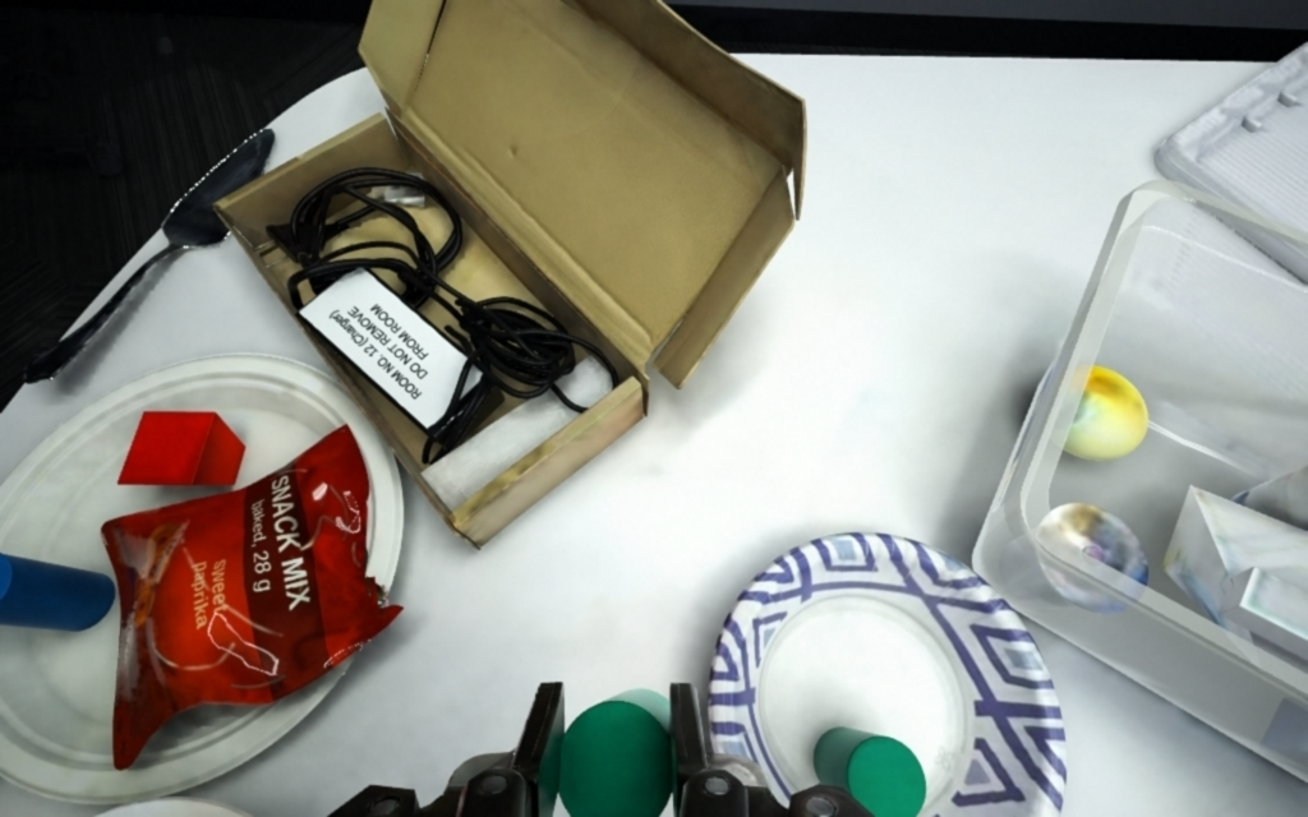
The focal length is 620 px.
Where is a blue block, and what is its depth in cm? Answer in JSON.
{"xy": [32, 600], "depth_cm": 27.8}
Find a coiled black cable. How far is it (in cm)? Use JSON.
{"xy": [471, 312], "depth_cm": 35.3}
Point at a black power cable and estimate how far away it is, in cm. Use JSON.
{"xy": [299, 239], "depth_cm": 38.7}
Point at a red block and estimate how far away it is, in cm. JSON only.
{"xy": [160, 443], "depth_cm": 32.2}
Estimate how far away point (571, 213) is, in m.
0.34
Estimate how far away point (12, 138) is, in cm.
136.1
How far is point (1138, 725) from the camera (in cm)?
29.5
